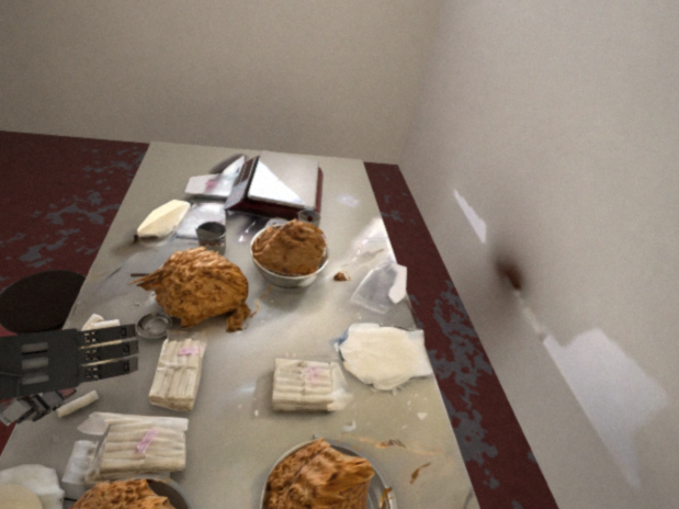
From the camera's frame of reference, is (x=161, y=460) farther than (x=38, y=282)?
No

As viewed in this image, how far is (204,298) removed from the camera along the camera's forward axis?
1068 millimetres

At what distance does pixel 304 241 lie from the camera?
1.217 m

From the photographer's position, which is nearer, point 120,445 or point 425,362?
point 120,445

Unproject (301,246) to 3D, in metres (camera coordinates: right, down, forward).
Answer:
(-0.114, -0.025, 1.216)

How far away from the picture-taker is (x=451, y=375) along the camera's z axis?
2132mm

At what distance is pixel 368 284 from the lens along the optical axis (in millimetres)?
1317

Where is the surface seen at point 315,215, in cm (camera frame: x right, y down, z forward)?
(-8.4, -13.5, 142.4)

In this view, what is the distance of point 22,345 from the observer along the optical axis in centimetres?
72.6

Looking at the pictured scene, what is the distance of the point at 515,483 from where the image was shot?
1.765 m

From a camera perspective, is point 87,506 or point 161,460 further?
point 161,460

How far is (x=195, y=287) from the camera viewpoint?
42.13 inches

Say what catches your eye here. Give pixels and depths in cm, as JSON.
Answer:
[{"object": "translucent plastic sheet", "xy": [377, 287], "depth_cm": 131.3}, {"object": "roll", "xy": [67, 409], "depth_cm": 86.6}]

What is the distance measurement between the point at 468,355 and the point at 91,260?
2.176 meters

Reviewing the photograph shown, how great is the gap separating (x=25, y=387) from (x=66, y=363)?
68 mm

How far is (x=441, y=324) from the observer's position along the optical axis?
2.395 metres

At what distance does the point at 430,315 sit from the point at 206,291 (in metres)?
1.640

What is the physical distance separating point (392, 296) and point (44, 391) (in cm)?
89.7
